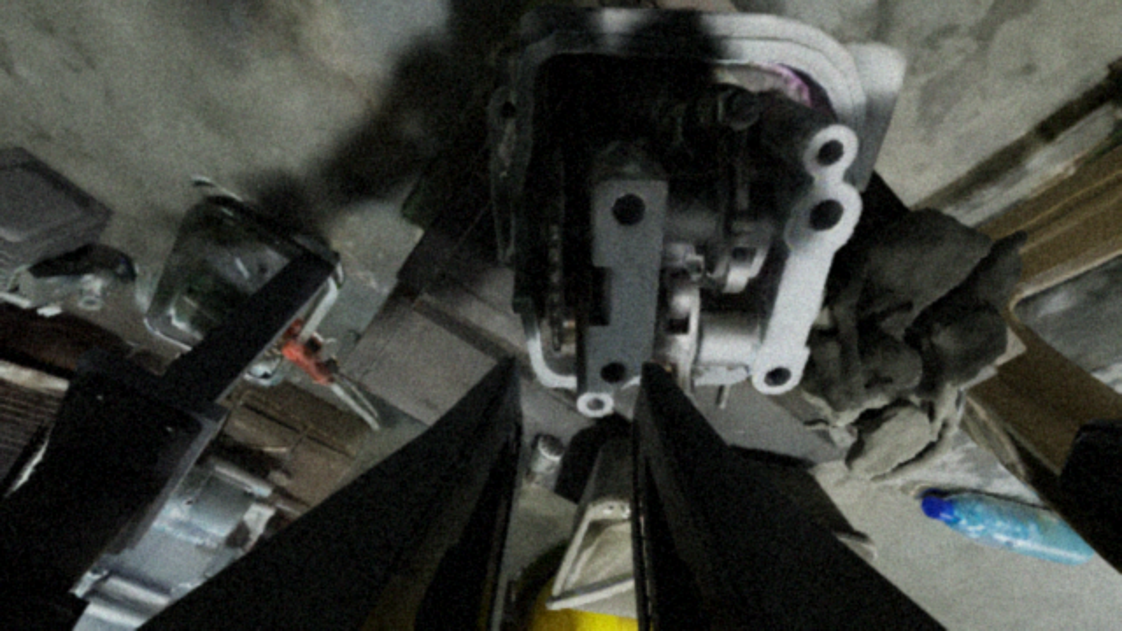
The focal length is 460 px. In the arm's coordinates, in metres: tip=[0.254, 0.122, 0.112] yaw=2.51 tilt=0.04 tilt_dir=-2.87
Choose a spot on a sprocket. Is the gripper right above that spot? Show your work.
Sprocket: pixel (554, 251)
Spot straight below the gripper: (577, 254)
Error right in the image ≈ -0.006 m
Error up in the image ≈ 0.013 m
Image right, in the arm's axes = (cos(yaw), sin(yaw)) = (cos(2.51), sin(2.51)) = (-0.807, 0.590)
Image up, in the arm's axes = (-sin(yaw), cos(yaw)) = (-0.590, -0.807)
Move = error right * image right + error up * image up = -0.006 * (-0.807, 0.590) + 0.013 * (-0.590, -0.807) = (-0.003, -0.014) m
Target = tip + move = (0.254, 0.122) + (-0.003, -0.014) = (0.251, 0.108) m
Distance to move = sqrt((-0.003)^2 + (-0.014)^2) = 0.014 m
Lined up (within 0.02 m)? 0.014 < 0.02, so yes
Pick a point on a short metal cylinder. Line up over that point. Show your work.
Short metal cylinder: pixel (544, 458)
Spot straight below the gripper: (577, 254)
Error right in the image ≈ -0.020 m
Error up in the image ≈ -0.174 m
Image right, in the arm's axes = (cos(yaw), sin(yaw)) = (cos(2.51), sin(2.51)) = (-0.807, 0.590)
Image up, in the arm's axes = (-sin(yaw), cos(yaw)) = (-0.590, -0.807)
Move = error right * image right + error up * image up = -0.020 * (-0.807, 0.590) + (-0.174) * (-0.590, -0.807) = (0.119, 0.129) m
Target = tip + move = (0.254, 0.122) + (0.119, 0.129) = (0.373, 0.251) m
Distance to move = sqrt(0.119^2 + 0.129^2) = 0.176 m
Lined up before the move (within 0.02 m)? 0.176 >= 0.02, so no
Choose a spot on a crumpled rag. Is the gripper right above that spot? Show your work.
Crumpled rag: pixel (938, 295)
Spot straight below the gripper: (577, 254)
Error right in the image ≈ 0.168 m
Error up in the image ≈ -0.043 m
Image right, in the arm's axes = (cos(yaw), sin(yaw)) = (cos(2.51), sin(2.51)) = (-0.807, 0.590)
Image up, in the arm's axes = (-sin(yaw), cos(yaw)) = (-0.590, -0.807)
Move = error right * image right + error up * image up = 0.168 * (-0.807, 0.590) + (-0.043) * (-0.590, -0.807) = (-0.110, 0.134) m
Target = tip + move = (0.254, 0.122) + (-0.110, 0.134) = (0.144, 0.256) m
Distance to move = sqrt((-0.110)^2 + 0.134^2) = 0.173 m
Lined up (within 0.02 m)? 0.173 >= 0.02, so no
